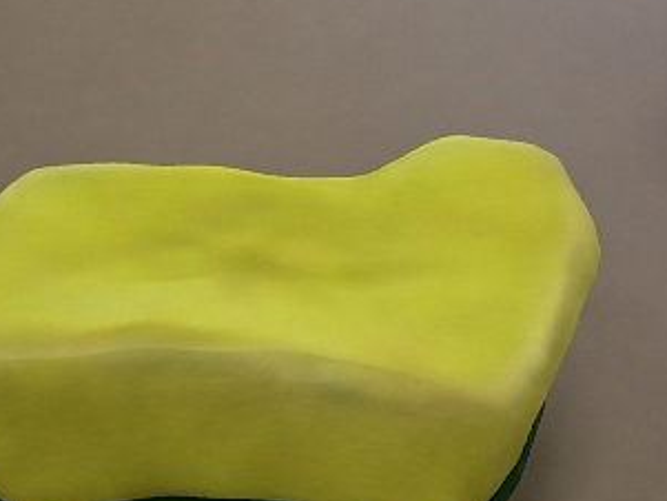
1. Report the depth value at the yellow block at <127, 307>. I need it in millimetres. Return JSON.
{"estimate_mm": 217}
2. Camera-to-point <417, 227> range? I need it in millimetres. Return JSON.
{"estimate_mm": 233}
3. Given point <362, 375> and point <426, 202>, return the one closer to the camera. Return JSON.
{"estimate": "point <362, 375>"}
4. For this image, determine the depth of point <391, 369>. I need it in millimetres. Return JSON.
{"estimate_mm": 206}
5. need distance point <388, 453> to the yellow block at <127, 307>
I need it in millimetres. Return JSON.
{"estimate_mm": 34}
